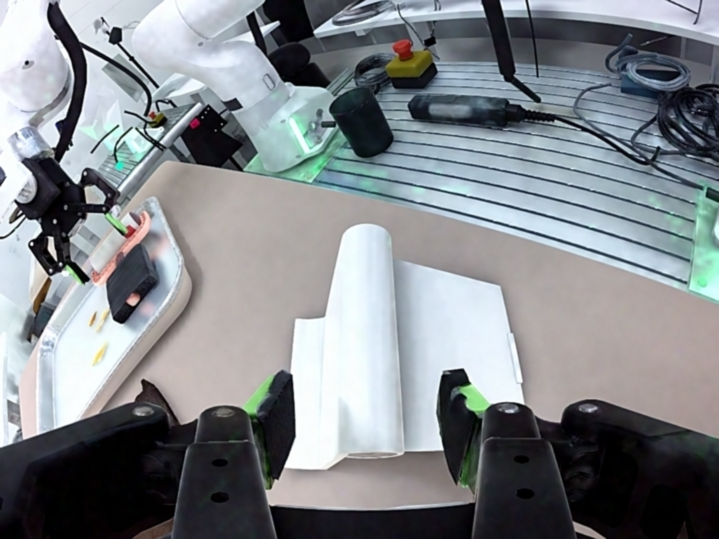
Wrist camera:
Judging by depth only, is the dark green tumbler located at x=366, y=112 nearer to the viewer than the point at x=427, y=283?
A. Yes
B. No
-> B
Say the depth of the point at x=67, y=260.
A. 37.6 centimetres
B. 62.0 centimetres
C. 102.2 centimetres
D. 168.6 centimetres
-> A
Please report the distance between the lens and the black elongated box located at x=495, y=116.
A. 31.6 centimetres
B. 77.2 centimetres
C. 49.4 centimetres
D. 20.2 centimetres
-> C
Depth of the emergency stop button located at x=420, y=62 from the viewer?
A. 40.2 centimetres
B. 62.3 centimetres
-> B
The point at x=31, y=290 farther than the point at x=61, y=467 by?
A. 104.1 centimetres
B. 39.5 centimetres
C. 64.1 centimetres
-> A
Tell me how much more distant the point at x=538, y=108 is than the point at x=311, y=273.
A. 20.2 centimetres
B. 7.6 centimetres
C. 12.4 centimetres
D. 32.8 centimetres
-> A
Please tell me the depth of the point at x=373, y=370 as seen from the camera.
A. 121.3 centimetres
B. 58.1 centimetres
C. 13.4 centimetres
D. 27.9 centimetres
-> C
